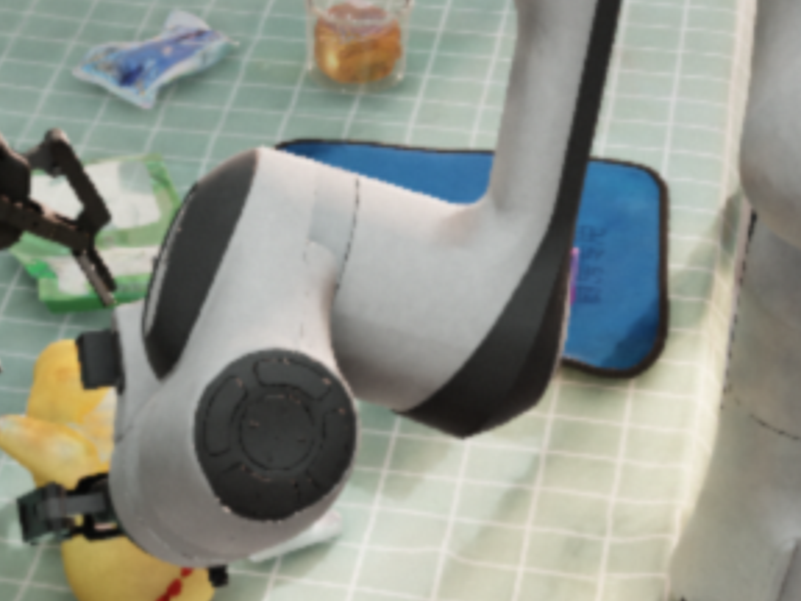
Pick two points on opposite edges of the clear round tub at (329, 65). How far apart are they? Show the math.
Actual size ≈ 7.4 cm
Edge pixels: (309, 53), (405, 56)
Size in pixels = √((405 − 309)² + (56 − 53)²) = 96 px
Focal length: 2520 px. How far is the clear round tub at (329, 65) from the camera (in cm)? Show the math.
Depth = focal length × actual size ÷ size in pixels = 2520 × 7.4 ÷ 96 = 194.2 cm
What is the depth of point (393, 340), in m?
1.094
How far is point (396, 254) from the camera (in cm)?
108.9
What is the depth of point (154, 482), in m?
1.095
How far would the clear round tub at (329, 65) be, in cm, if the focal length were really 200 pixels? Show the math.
Depth = focal length × actual size ÷ size in pixels = 200 × 7.4 ÷ 96 = 15.4 cm
